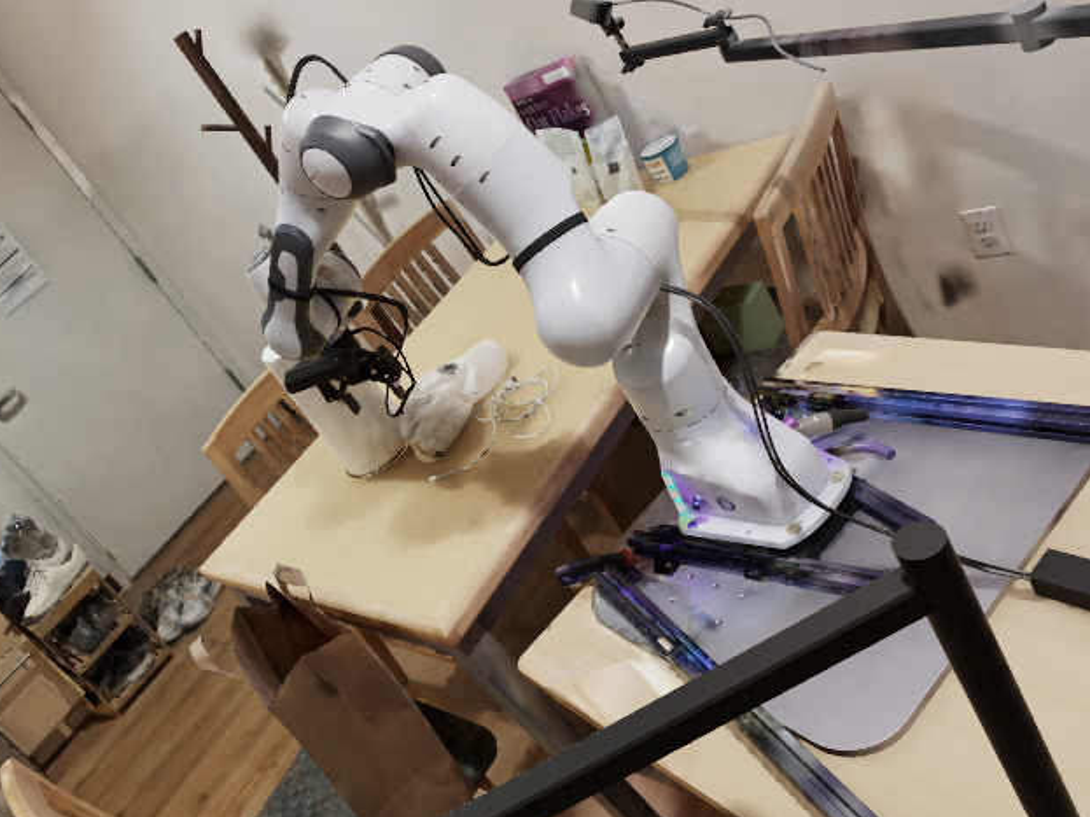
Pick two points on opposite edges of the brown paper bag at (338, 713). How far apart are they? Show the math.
Physical span ≈ 16.1 cm
Opposite edges: (302, 748), (388, 666)
Span in pixels = sqrt((388 - 302)^2 + (748 - 666)^2) = 119 px
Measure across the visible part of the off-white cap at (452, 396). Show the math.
Physical span ≈ 10.7 cm
Opposite edges: (425, 375), (470, 409)
Span in pixels = sqrt((470 - 425)^2 + (409 - 375)^2) = 56 px
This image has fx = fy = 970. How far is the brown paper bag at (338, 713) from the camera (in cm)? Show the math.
Depth = focal length * physical span / span in pixels = 970 * 16.1 / 119 = 131.2 cm
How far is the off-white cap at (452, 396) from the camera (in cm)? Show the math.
Depth = focal length * physical span / span in pixels = 970 * 10.7 / 56 = 185.3 cm
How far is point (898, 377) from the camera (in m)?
1.292
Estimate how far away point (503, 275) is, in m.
2.244
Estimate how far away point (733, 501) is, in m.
1.130
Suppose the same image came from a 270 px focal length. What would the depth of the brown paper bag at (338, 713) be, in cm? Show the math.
Depth = focal length * physical span / span in pixels = 270 * 16.1 / 119 = 36.5 cm
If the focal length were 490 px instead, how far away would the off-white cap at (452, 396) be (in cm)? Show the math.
Depth = focal length * physical span / span in pixels = 490 * 10.7 / 56 = 93.6 cm
